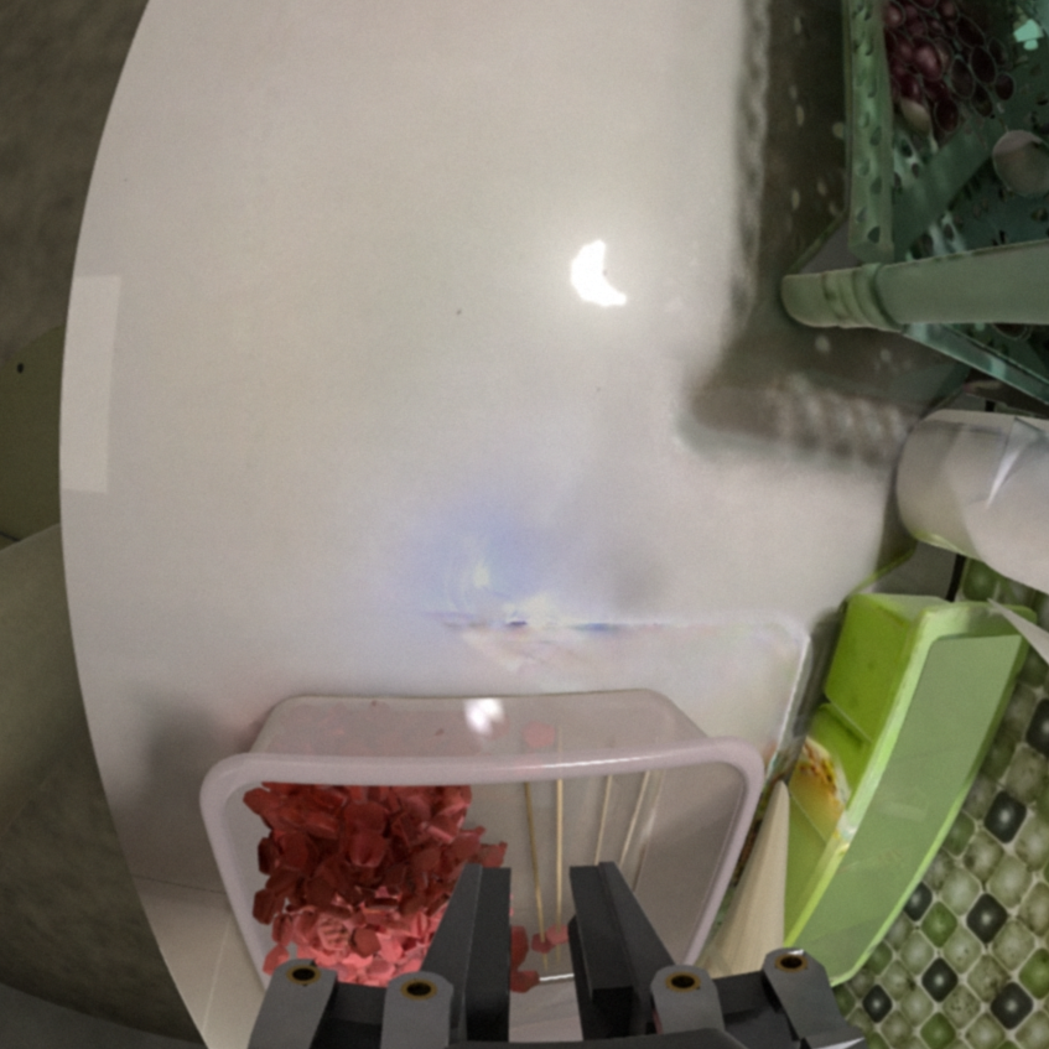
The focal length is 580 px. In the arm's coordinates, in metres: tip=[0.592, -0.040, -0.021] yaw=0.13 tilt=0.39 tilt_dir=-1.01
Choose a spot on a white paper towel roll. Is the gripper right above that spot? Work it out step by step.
White paper towel roll: pixel (1016, 477)
Going straight down, the gripper lands at: (504, 771)
Offset right in the picture ~ 0.234 m
Offset up in the picture ~ 0.102 m
Picture right, in the arm's axes = (cos(yaw), sin(yaw)) = (cos(0.13), sin(0.13)) = (0.992, 0.130)
Picture up, in the arm's axes = (-sin(yaw), cos(yaw)) = (-0.130, 0.992)
Move = offset right * picture right + offset up * picture up = 0.234 * (0.992, 0.130) + 0.102 * (-0.130, 0.992) = (0.219, 0.132) m
Target = tip + move = (0.592, -0.040) + (0.219, 0.132) = (0.811, 0.092) m
Length of the move = sqrt(0.219**2 + 0.132**2) = 0.256 m
Lined up (within 0.02 m)? 0.256 >= 0.02, so no
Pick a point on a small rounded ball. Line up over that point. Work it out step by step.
Small rounded ball: pixel (1017, 161)
Going straight down, the gripper lands at: (504, 771)
Offset right in the picture ~ 0.287 m
Offset up in the picture ~ 0.277 m
Picture right, in the arm's axes = (cos(yaw), sin(yaw)) = (cos(0.13), sin(0.13)) = (0.992, 0.130)
Picture up, in the arm's axes = (-sin(yaw), cos(yaw)) = (-0.130, 0.992)
Move = offset right * picture right + offset up * picture up = 0.287 * (0.992, 0.130) + 0.277 * (-0.130, 0.992) = (0.249, 0.312) m
Target = tip + move = (0.592, -0.040) + (0.249, 0.312) = (0.841, 0.272) m
Length of the move = sqrt(0.249**2 + 0.312**2) = 0.399 m
Lined up before moving (within 0.02 m)? 0.399 >= 0.02, so no
